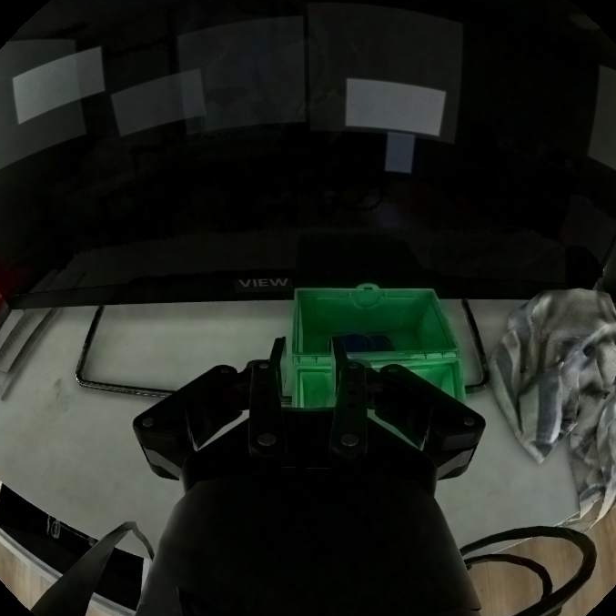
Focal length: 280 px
Question: Specify the displacement of the fingertips to the striped cloth at 568,378, resolved along the gripper's left-right, up-down and forward-back axes. Report lengths in cm. Number only. Count right and down and forward as positive.
Answer: (27.2, 4.7, 0.6)

Question: Tell me how far the end effector's fingertips are from the spot at 489,197. Report lengths in cm. Number only.
Answer: 21.1

Question: Give me the fingertip distance to the spot at 201,288. Report lengths in cm. Number only.
Answer: 15.5

Question: How far does the arm still need to advance before the fingertips are even with the spot at 305,136 in cm? Number only.
Answer: 4.4

Question: End effector frame, image vertical: up or down toward the spot at 305,136?
Answer: up

